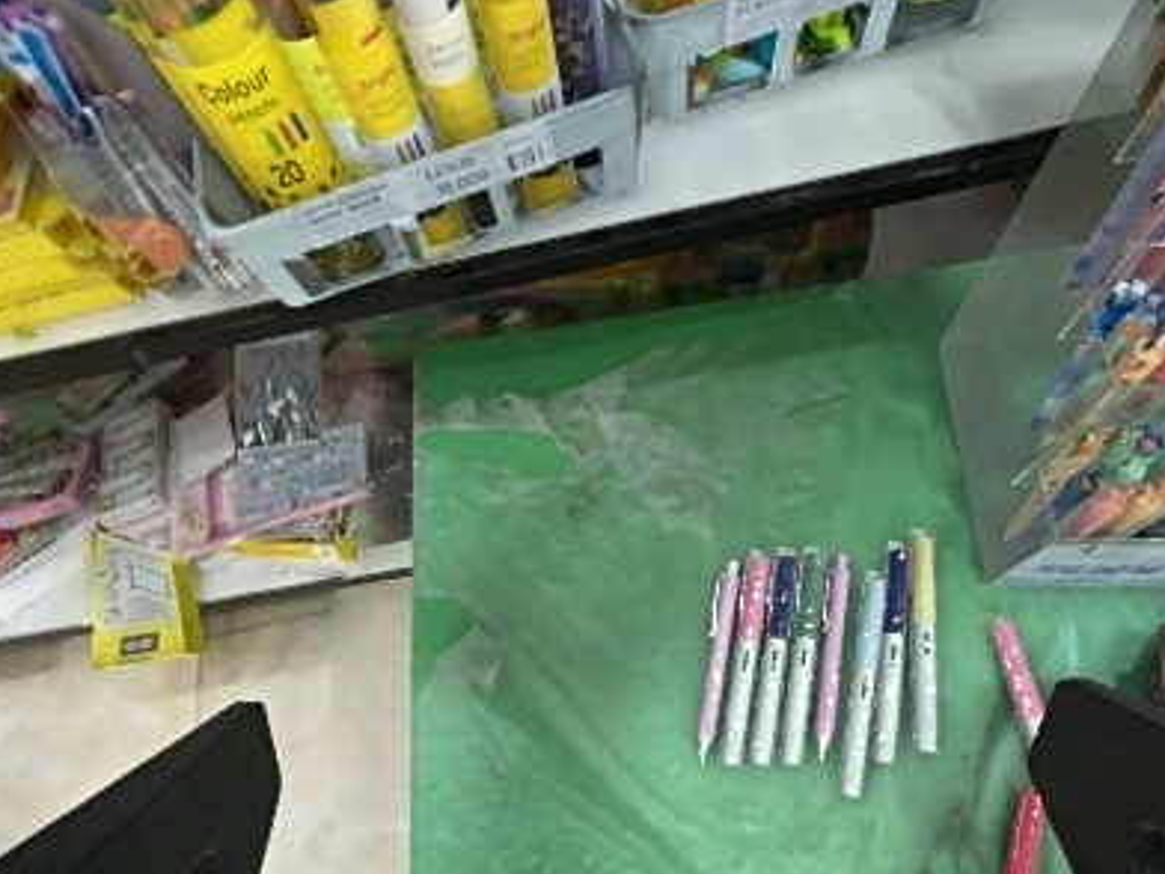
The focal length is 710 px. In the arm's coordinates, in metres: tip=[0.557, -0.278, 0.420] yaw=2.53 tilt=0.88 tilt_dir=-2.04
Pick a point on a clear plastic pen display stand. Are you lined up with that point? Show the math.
Clear plastic pen display stand: at (1133, 197)
Spot straight below the gripper: (679, 777)
Offset right in the picture: about 0.217 m
Offset up in the picture: about 0.233 m
Picture right, in the arm's axes = (cos(yaw), sin(yaw)) = (cos(2.53), sin(2.53)) = (-0.819, 0.574)
Picture up, in the arm's axes = (-sin(yaw), cos(yaw)) = (-0.574, -0.819)
Move = offset right * picture right + offset up * picture up = 0.217 * (-0.819, 0.574) + 0.233 * (-0.574, -0.819) = (-0.311, -0.066) m
Target = tip + move = (0.557, -0.278) + (-0.311, -0.066) = (0.246, -0.344) m
Distance to move = sqrt((-0.311)^2 + (-0.066)^2) = 0.318 m
Lined up (within 0.02 m)? 0.318 >= 0.02, so no
